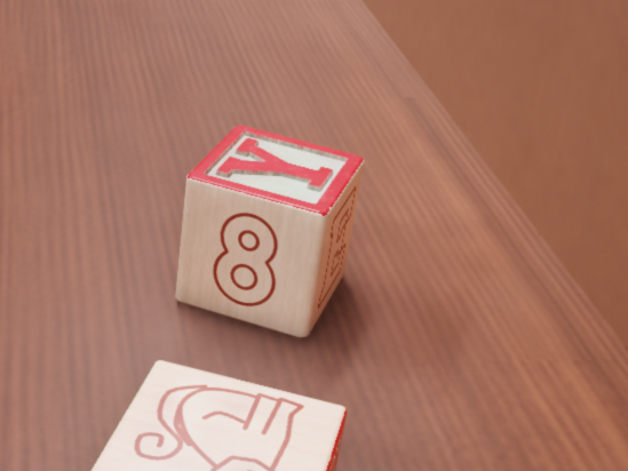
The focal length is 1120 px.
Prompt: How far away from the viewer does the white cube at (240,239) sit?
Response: 22.3 centimetres

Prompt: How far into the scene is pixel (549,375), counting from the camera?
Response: 23.2 centimetres

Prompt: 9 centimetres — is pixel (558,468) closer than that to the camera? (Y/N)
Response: N

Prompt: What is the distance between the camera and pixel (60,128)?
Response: 30.0 centimetres

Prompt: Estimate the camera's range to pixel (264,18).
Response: 39.9 centimetres

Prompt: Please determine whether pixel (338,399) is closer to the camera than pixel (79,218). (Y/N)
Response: Y

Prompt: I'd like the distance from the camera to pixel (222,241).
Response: 22.5 centimetres

